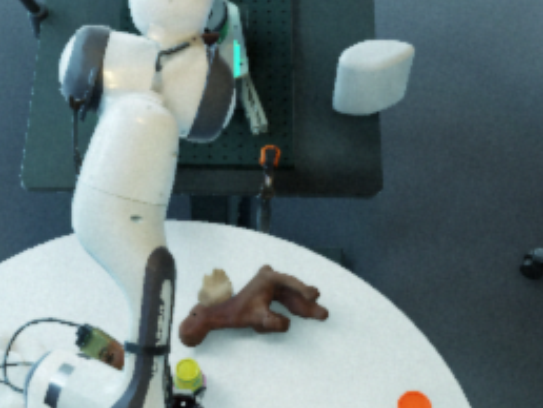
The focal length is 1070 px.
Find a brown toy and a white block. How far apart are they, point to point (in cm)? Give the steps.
Brown toy: at (257, 314), depth ≈ 166.4 cm
White block: at (379, 87), depth ≈ 177.7 cm
Difference in the image plane ≈ 43.1 cm
Depth difference = 177.7 − 166.4 = 11.3 cm
Distance = √(difference in the image plane² + depth difference²) = √(43.1² + 11.3²) = 44.6 cm
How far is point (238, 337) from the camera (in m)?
1.706
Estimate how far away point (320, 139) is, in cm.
182.0
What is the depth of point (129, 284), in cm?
124.9
